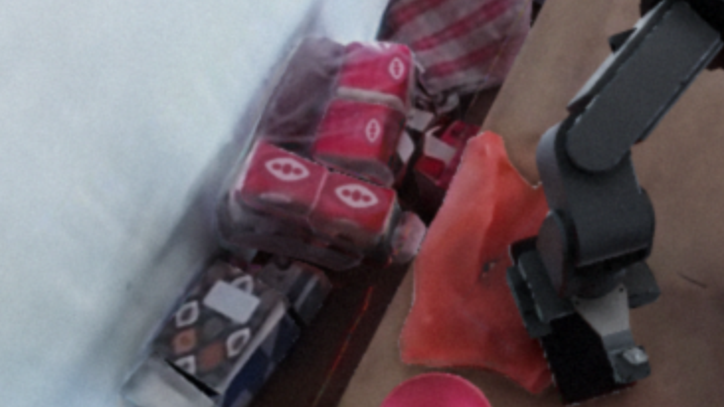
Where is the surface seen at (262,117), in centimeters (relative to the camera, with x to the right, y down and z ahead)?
(-13.2, -11.4, 113.8)

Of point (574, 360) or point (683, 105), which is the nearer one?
point (574, 360)

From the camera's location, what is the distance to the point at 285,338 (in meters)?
1.194

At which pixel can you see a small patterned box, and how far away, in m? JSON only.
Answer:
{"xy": [204, 352], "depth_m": 1.109}

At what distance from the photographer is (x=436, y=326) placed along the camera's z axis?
0.841 meters

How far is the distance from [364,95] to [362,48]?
0.259 feet

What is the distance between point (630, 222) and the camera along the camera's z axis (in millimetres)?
620

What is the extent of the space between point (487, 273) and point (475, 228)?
0.174 ft

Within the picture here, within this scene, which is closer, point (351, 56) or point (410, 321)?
point (410, 321)

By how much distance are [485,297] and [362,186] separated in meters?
0.331

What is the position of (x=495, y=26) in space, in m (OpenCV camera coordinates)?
(0.216, -0.286, 1.363)

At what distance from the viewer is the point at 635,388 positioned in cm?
78.6

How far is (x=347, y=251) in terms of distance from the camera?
1.134 m

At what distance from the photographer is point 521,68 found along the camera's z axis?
3.250 ft

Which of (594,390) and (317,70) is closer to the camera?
(594,390)

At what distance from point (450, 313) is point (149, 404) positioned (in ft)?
1.562

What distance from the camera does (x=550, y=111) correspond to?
954mm

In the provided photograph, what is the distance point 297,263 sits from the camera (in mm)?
1212
